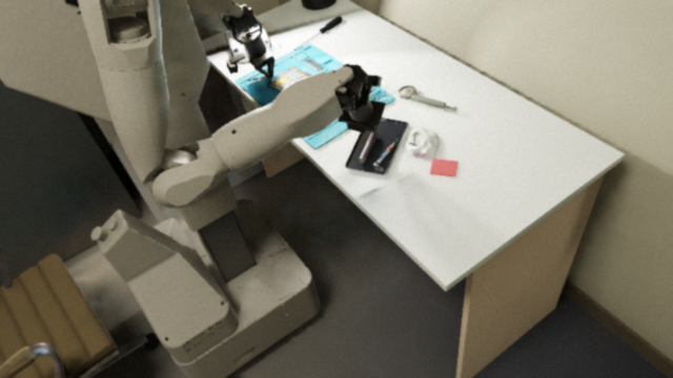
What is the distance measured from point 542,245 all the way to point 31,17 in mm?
1229

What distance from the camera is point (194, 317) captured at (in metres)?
1.485

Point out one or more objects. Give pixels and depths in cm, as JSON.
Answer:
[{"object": "flat red rectangle", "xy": [435, 167], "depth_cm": 126.0}, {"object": "black tablet back cover", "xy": [393, 127], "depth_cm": 138.2}]

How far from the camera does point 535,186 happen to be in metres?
1.183

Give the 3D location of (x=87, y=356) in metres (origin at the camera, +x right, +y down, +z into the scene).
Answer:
(-0.680, 0.458, 1.391)

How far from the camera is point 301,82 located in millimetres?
1087

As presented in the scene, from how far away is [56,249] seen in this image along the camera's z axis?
2.149 metres

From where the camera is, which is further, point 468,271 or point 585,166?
point 585,166

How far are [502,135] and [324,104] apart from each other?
1.693 feet

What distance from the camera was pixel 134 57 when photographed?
2.882ft

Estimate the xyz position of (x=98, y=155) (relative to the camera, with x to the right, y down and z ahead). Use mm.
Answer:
(-944, -131, 2017)

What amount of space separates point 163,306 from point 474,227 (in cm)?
91.6

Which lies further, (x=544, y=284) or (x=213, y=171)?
(x=544, y=284)

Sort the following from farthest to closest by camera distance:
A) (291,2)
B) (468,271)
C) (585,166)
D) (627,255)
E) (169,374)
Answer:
(291,2), (169,374), (627,255), (585,166), (468,271)

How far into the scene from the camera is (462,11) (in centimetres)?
151.8

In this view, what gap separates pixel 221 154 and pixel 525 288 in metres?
0.918

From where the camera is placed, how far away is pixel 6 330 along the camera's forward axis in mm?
1483

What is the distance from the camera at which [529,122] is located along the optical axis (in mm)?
1331
